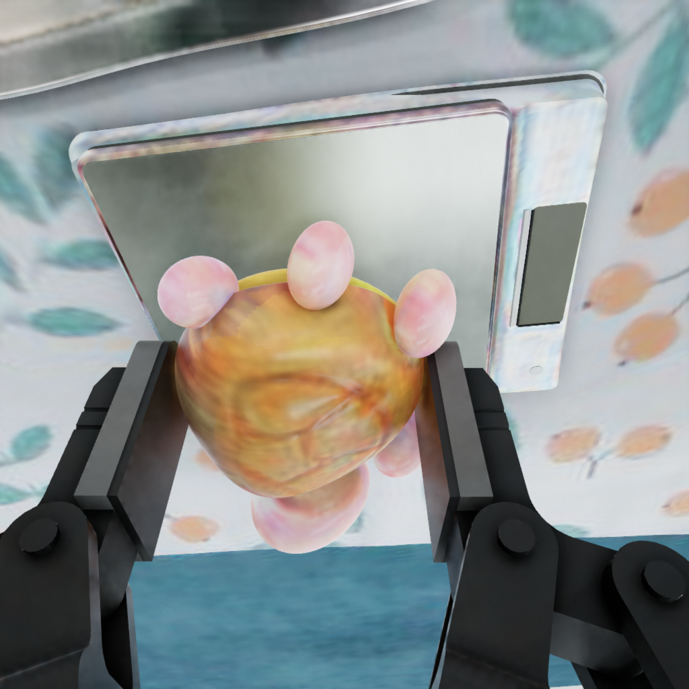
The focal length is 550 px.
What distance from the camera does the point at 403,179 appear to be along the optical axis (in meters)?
0.125

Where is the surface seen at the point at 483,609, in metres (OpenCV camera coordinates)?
(0.018, 0.034, 0.070)

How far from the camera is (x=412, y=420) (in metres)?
0.123

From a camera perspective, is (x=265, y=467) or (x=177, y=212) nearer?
(x=265, y=467)

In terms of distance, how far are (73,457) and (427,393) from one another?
2.50 inches

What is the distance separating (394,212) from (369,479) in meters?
0.064

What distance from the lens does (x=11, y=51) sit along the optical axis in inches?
4.10

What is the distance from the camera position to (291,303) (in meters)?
0.091

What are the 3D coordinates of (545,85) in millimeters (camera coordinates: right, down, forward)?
(46, -59, 125)

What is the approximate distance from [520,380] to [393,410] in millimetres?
95

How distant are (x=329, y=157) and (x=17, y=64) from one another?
6.3cm

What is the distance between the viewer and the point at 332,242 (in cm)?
8.5

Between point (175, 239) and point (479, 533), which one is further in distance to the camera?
point (175, 239)

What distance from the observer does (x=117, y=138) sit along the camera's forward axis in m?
0.128

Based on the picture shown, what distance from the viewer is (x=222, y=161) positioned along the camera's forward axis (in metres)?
0.122

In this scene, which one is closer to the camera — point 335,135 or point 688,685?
point 688,685

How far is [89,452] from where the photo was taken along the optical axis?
0.093 meters
